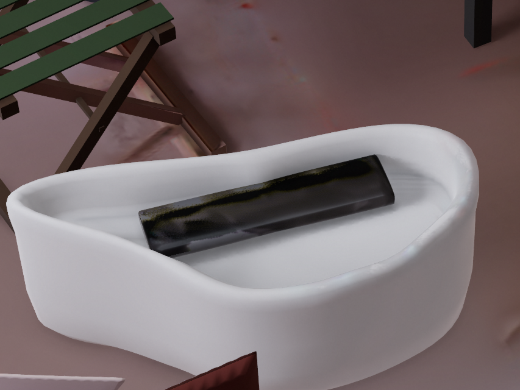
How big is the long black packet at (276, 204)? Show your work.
Actual span ≈ 32.8 cm
Endpoints: (144, 237), (387, 178)
Span in pixels = sqrt((387 - 144)^2 + (237 - 178)^2) = 250 px
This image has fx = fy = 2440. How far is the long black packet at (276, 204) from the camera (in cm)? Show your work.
Depth = focal length * actual span / span in pixels = 2440 * 32.8 / 250 = 320.1 cm
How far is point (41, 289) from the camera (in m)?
3.24
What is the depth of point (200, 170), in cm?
319.0
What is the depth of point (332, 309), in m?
3.08
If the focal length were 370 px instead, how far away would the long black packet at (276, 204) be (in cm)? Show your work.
Depth = focal length * actual span / span in pixels = 370 * 32.8 / 250 = 48.5 cm
